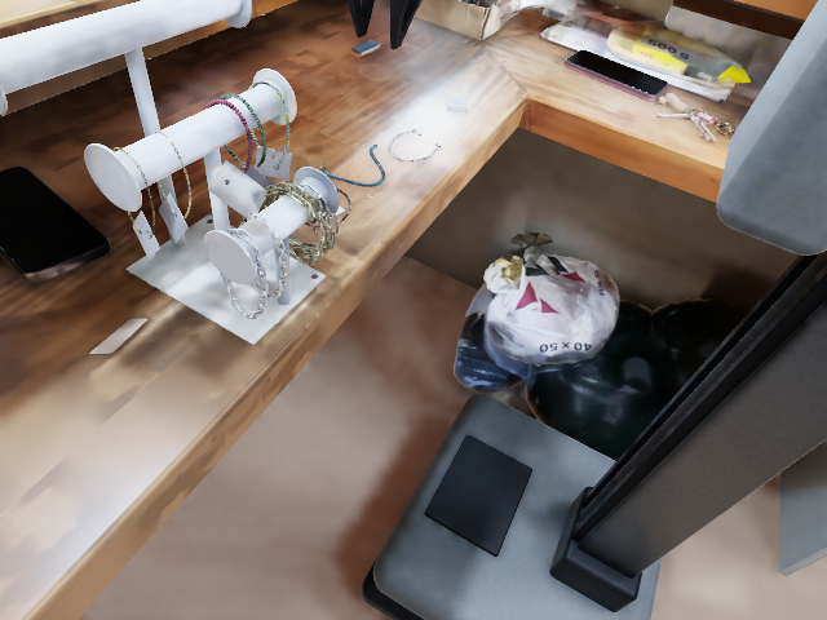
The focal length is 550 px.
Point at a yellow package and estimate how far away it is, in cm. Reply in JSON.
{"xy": [644, 36], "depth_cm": 96.7}
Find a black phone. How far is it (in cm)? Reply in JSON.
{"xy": [598, 65], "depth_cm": 91.6}
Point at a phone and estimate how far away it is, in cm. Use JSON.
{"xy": [27, 212], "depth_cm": 48.1}
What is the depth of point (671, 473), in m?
0.706
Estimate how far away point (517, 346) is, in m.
1.245
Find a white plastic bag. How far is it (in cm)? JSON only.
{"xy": [536, 314], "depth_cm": 122.8}
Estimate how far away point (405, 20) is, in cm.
50.1
